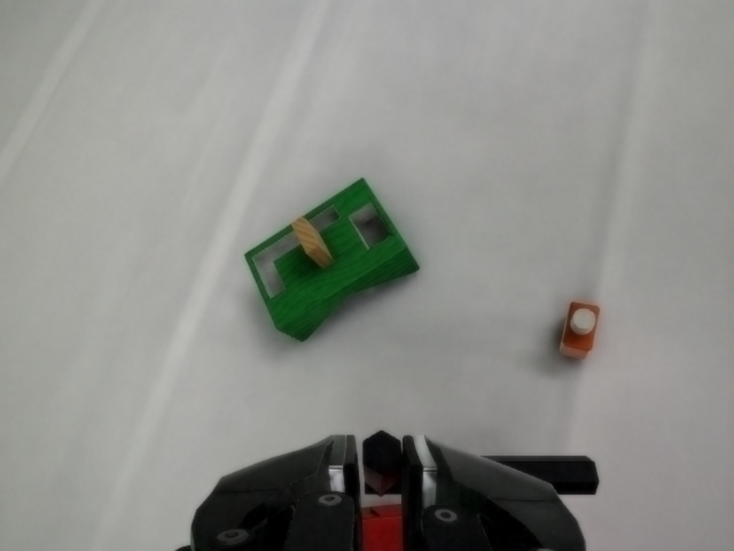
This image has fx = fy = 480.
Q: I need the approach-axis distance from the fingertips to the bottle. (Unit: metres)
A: 0.117 m
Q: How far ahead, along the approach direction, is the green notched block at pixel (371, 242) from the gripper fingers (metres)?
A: 0.181 m
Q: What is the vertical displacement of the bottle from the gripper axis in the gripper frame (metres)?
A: Up 0.038 m
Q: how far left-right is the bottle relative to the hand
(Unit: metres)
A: Right 0.098 m
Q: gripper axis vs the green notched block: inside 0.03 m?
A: No
